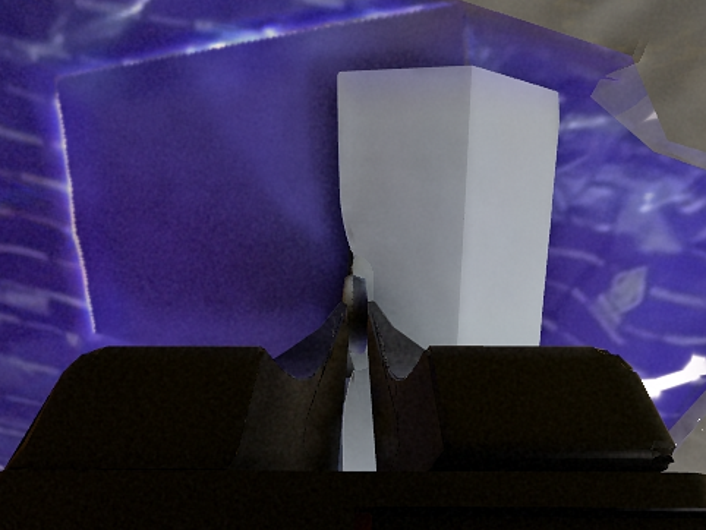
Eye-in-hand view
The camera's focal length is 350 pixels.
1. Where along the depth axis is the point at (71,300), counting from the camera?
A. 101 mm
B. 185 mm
B
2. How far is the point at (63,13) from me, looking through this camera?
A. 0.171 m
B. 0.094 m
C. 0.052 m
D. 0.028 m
A
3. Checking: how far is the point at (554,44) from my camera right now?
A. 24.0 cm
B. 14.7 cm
B
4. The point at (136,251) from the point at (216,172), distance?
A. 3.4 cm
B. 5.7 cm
B
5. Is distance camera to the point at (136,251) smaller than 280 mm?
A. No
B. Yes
B
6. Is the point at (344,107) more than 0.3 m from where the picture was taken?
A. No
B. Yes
A
